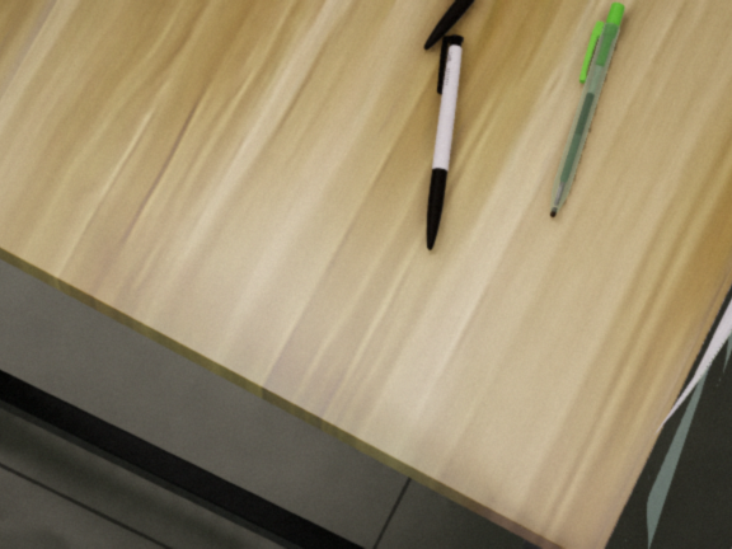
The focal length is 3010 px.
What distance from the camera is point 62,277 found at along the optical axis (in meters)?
1.827

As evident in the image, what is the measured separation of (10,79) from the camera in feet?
6.127

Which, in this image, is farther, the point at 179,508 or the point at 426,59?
the point at 179,508

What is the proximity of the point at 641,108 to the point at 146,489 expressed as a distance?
0.818m

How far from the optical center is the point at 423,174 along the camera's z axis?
185.3 cm

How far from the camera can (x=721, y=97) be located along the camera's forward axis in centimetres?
187.3

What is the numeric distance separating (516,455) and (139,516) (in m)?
0.800

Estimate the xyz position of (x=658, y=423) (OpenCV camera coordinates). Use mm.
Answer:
(176, 90, 1805)

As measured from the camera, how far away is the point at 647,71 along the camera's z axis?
187.7cm

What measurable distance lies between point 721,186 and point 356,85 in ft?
0.768

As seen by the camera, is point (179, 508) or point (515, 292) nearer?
point (515, 292)

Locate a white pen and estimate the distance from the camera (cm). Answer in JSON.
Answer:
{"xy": [447, 93], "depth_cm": 186.0}

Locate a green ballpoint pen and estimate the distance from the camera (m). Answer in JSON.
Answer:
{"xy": [569, 155], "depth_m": 1.847}

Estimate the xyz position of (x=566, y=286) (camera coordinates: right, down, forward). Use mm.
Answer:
(122, 7, 1832)

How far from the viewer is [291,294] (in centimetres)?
182.7

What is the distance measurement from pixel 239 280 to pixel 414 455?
153 millimetres

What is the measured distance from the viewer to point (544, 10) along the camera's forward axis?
188.9 centimetres

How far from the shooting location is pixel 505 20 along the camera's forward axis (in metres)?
1.886
